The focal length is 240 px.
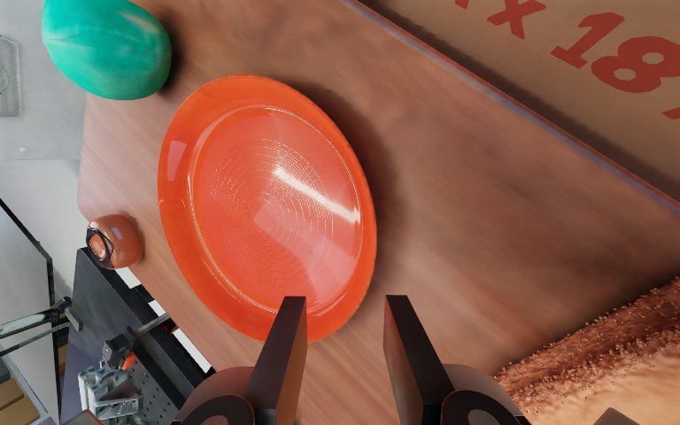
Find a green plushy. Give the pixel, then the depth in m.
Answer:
(92, 30), 0.142 m

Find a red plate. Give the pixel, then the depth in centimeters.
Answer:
(225, 212), 19.2 centimeters

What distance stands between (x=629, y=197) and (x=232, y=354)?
308 millimetres

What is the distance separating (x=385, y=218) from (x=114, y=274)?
0.44 m

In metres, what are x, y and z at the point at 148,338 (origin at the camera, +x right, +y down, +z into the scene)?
(-0.274, 0.180, 0.336)

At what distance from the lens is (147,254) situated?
263 mm

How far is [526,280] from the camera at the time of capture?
0.394ft

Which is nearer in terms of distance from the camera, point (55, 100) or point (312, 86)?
point (312, 86)

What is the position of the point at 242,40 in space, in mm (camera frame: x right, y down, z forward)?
(-65, -114, 156)

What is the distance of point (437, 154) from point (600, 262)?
0.286 ft

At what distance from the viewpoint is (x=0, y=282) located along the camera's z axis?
26.66 inches

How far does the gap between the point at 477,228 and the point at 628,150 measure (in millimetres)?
92

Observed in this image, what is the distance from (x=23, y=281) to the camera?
58.4 centimetres

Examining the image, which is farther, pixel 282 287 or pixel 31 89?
pixel 31 89

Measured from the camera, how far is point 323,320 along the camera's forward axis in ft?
0.54

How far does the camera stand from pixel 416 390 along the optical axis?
47 millimetres

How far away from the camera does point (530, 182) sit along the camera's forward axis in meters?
0.11

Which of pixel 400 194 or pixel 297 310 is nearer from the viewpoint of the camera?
pixel 297 310

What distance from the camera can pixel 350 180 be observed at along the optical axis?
144mm
